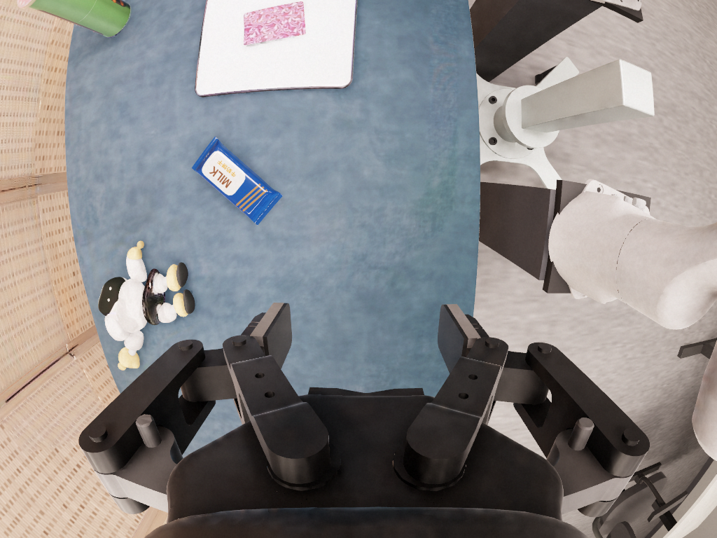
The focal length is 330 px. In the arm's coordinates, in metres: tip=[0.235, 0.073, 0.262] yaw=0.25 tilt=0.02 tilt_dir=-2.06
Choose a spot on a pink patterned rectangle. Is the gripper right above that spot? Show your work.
Pink patterned rectangle: at (271, 24)
Going straight down, the gripper lands at: (367, 225)
Error right in the picture ≈ -0.133 m
Error up in the picture ≈ 0.289 m
Picture right, in the arm's axes = (cos(yaw), sin(yaw)) = (cos(0.25), sin(0.25)) = (0.969, 0.247)
Picture up, in the arm's axes = (-sin(yaw), cos(yaw)) = (-0.247, 0.969)
Move = error right × picture right + error up × picture up = -0.133 × (0.969, 0.247) + 0.289 × (-0.247, 0.969) = (-0.200, 0.247) m
New position = tip + move = (0.235, 0.073) + (-0.200, 0.247) = (0.035, 0.320) m
Distance to move = √((-0.200)² + 0.247²) = 0.318 m
Lined up (within 0.02 m)? 0.318 ≥ 0.02, so no
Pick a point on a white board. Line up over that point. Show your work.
White board: at (227, 67)
Going straight down, the gripper lands at: (367, 225)
Error right in the picture ≈ -0.194 m
Error up in the picture ≈ 0.230 m
Picture right, in the arm's axes = (cos(yaw), sin(yaw)) = (cos(0.25), sin(0.25)) = (0.969, 0.247)
Picture up, in the arm's axes = (-sin(yaw), cos(yaw)) = (-0.247, 0.969)
Move = error right × picture right + error up × picture up = -0.194 × (0.969, 0.247) + 0.230 × (-0.247, 0.969) = (-0.245, 0.175) m
New position = tip + move = (0.235, 0.073) + (-0.245, 0.175) = (-0.010, 0.248) m
Distance to move = √((-0.245)² + 0.175²) = 0.301 m
Already lined up (within 0.02 m)? 0.301 ≥ 0.02, so no
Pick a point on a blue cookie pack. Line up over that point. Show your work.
Blue cookie pack: at (211, 167)
Going straight down, the gripper lands at: (367, 225)
Error right in the picture ≈ -0.206 m
Error up in the picture ≈ 0.086 m
Picture right, in the arm's axes = (cos(yaw), sin(yaw)) = (cos(0.25), sin(0.25)) = (0.969, 0.247)
Picture up, in the arm's axes = (-sin(yaw), cos(yaw)) = (-0.247, 0.969)
Move = error right × picture right + error up × picture up = -0.206 × (0.969, 0.247) + 0.086 × (-0.247, 0.969) = (-0.221, 0.032) m
New position = tip + move = (0.235, 0.073) + (-0.221, 0.032) = (0.014, 0.105) m
Distance to move = √((-0.221)² + 0.032²) = 0.223 m
Already lined up (within 0.02 m)? 0.223 ≥ 0.02, so no
